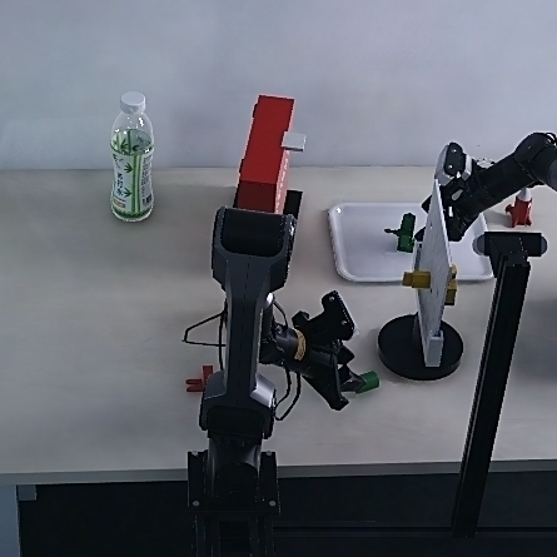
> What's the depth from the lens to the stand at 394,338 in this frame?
2.6 metres.
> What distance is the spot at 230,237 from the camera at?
2.1 metres.
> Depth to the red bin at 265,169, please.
2.6 metres.
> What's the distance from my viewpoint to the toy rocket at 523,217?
2.8 metres.
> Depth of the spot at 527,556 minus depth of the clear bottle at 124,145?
-0.4 metres.
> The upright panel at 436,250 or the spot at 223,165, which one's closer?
The upright panel at 436,250.
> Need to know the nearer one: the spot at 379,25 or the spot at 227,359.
The spot at 227,359.
